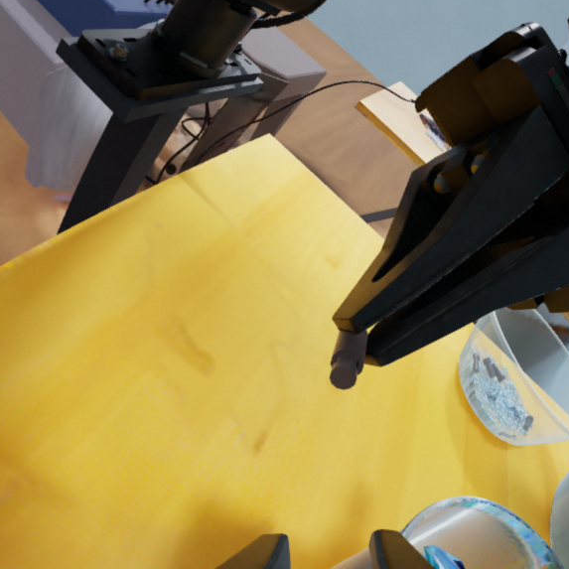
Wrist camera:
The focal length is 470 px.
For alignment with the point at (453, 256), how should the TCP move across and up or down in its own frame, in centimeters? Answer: Right: 3.2cm / up: 5.4cm.
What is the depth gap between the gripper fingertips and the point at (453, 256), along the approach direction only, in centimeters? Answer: 4.8cm.
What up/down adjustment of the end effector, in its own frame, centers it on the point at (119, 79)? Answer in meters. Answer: Up: 0.155m.
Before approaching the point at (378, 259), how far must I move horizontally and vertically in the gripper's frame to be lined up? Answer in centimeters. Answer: Right: 1.4cm / up: 5.2cm.
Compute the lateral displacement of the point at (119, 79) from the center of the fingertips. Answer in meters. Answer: Left: 0.139m.
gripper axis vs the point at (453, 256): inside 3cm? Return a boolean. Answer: False
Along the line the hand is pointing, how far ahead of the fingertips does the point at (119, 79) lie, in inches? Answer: 7.6in.
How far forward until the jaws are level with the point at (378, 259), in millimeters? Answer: 73mm.
